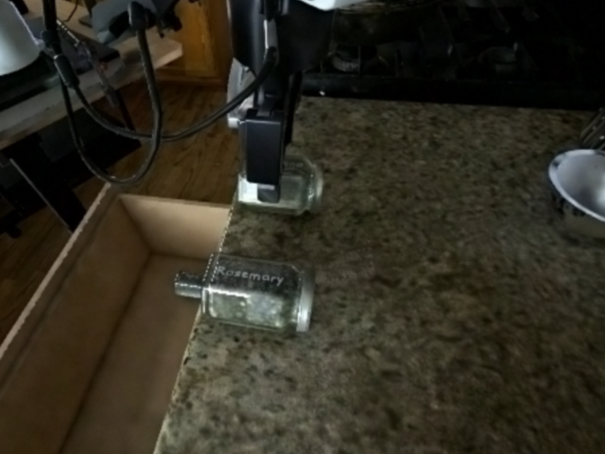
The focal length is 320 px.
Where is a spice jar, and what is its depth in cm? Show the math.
Pixel: (253, 279)
Endpoints: (200, 285), (300, 299)
Apparent size = √((300 - 200)² + (299 - 285)²) = 101 px
True size ≈ 7.9 cm
Depth = focal length · true size / apparent size = 320 · 7.9 / 101 = 25.0 cm
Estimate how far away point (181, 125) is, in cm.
207.7
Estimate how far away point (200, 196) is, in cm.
169.8
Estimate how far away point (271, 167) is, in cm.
24.3
